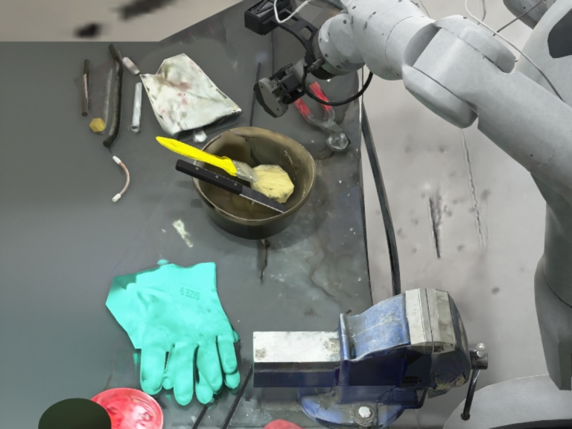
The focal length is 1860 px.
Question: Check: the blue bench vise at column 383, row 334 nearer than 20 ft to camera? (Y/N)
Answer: Y.

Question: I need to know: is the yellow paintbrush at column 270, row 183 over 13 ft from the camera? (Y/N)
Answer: N.

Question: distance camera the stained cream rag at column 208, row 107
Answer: 9.3 ft or so.

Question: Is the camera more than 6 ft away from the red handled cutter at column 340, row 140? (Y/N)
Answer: Y.

